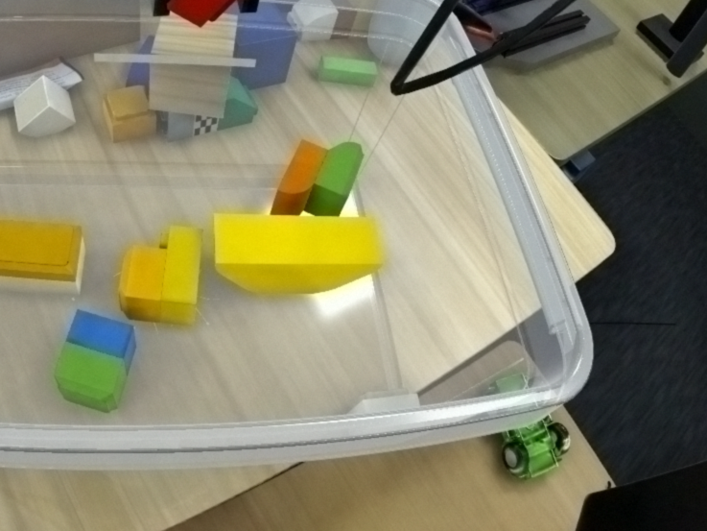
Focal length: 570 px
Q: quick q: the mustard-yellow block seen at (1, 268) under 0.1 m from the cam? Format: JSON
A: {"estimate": false}
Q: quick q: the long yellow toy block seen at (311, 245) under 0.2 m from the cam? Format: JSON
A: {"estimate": false}
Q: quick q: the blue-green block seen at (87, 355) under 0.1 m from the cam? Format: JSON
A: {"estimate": false}
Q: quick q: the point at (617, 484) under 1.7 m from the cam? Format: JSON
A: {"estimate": true}
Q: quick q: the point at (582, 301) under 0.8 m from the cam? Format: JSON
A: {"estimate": false}
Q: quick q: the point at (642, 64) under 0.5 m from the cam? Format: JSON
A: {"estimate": false}
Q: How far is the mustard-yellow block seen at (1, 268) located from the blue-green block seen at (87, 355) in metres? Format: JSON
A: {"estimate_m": 0.073}
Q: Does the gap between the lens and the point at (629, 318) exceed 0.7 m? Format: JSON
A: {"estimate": true}
